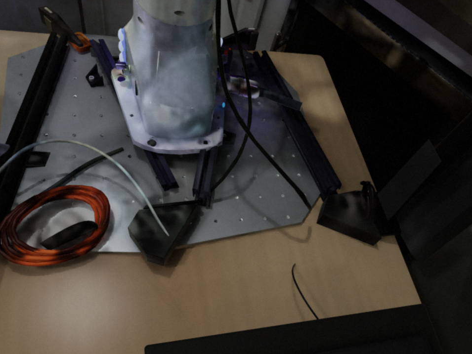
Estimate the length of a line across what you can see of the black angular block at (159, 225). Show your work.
Real span ≈ 6.9 cm
Edge pixels: (137, 211), (181, 238)
Span in the image = √((181 − 137)² + (238 − 211)²) = 52 px
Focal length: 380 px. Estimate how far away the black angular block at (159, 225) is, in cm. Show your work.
Depth = focal length × real span ÷ span in the image = 380 × 6.9 ÷ 52 = 50.4 cm
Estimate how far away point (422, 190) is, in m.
0.563
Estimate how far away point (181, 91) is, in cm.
53.5
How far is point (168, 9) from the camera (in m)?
0.478
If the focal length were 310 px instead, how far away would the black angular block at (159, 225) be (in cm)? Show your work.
Depth = focal length × real span ÷ span in the image = 310 × 6.9 ÷ 52 = 41.1 cm
